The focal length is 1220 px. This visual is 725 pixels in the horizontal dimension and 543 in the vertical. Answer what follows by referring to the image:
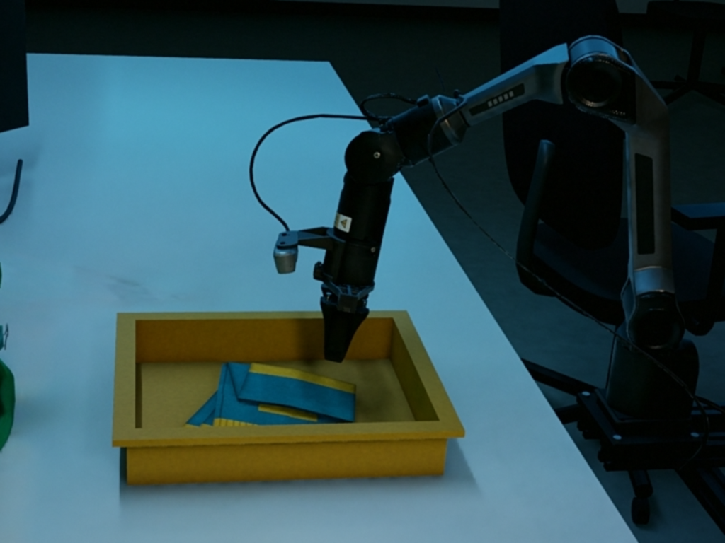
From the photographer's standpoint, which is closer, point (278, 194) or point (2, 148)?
point (278, 194)

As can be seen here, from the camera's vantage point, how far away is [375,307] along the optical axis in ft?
5.509

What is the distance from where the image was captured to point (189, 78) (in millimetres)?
2816

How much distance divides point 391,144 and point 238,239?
619 millimetres

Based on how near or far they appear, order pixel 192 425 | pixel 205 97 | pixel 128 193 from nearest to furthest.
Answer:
1. pixel 192 425
2. pixel 128 193
3. pixel 205 97

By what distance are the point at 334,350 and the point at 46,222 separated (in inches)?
28.01

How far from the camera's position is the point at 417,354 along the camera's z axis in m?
1.412

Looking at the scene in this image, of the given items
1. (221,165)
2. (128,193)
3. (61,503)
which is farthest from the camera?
(221,165)

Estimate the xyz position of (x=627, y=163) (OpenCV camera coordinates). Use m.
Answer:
(0.286, -0.117, 1.322)

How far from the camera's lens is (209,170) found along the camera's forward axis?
219.1 cm

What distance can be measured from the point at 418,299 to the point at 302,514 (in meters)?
0.567

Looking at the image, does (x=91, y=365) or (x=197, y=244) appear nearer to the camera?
(x=91, y=365)

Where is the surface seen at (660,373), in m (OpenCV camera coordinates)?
(0.336, 0.115, 1.377)

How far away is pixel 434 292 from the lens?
5.720ft

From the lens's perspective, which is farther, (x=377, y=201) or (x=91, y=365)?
(x=91, y=365)

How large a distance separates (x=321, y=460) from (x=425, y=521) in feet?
0.415

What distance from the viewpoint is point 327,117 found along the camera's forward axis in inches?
53.13

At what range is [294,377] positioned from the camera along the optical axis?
1.399m

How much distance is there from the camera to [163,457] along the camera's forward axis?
48.16 inches

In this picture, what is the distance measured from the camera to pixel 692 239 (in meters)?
2.812

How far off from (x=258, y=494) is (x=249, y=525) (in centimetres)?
5.5

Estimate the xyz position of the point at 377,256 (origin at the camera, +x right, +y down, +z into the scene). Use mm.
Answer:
(16, -17, 1368)

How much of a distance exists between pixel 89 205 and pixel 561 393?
152.2 centimetres
